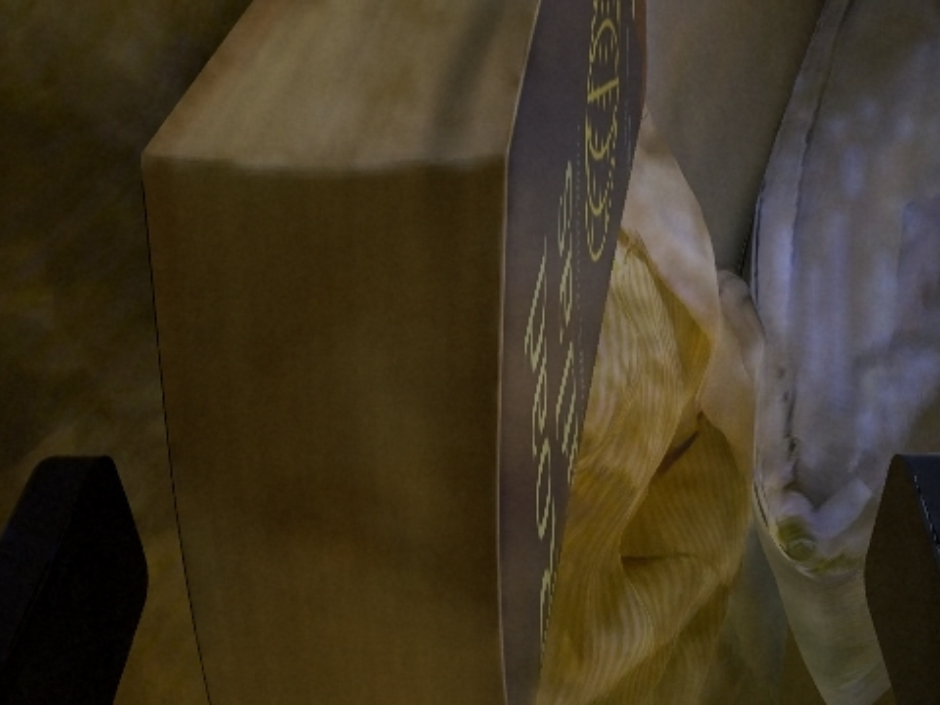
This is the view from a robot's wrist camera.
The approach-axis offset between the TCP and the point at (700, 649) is 205 mm.
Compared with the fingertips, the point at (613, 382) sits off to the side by 20 mm right.
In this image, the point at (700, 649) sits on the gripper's right.
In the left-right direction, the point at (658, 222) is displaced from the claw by 42 mm right.
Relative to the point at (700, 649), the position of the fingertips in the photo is higher.
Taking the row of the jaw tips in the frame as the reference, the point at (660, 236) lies above it.
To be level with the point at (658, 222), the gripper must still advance 221 mm.
